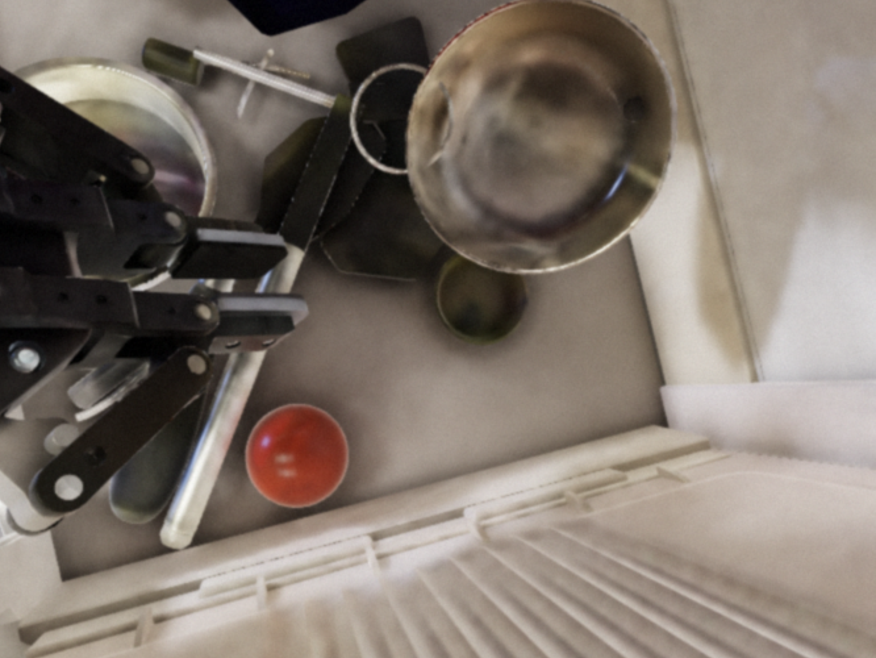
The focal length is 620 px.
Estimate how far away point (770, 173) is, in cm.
20.8
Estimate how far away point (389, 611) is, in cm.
16.2
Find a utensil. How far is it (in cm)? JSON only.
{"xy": [184, 62], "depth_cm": 24.6}
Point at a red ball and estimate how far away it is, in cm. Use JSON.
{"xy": [303, 463], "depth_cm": 22.2}
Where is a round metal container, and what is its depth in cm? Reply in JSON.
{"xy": [563, 180], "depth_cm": 22.1}
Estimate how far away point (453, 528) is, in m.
0.218
